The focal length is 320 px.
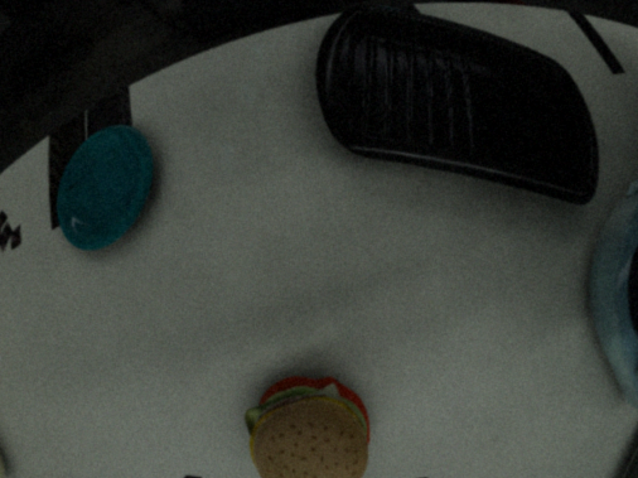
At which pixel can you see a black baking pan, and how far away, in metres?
(367, 82), 0.235 metres

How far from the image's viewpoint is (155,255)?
0.698ft

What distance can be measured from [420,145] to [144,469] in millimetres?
322

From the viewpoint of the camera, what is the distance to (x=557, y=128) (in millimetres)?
237

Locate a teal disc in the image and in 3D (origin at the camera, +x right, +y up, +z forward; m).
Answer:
(101, 202), at (-0.174, 0.032, 0.215)

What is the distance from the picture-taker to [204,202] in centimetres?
22.0

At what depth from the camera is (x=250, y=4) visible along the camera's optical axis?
0.836 ft

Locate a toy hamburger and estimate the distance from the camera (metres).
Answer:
(298, 425), 0.141 metres

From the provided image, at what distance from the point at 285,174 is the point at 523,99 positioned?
0.767 feet

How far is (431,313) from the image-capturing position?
20.9 centimetres

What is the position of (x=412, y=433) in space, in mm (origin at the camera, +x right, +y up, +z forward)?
(69, -139, 194)

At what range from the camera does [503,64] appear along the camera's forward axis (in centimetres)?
23.9

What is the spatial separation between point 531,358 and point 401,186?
173 mm

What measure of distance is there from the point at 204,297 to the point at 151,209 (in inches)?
3.11

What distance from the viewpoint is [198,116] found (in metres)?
0.232

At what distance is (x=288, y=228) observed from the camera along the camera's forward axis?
217 mm

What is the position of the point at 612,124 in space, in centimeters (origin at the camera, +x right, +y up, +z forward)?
(34.1, 14.2, 24.6)

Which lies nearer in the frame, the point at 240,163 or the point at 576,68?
the point at 240,163
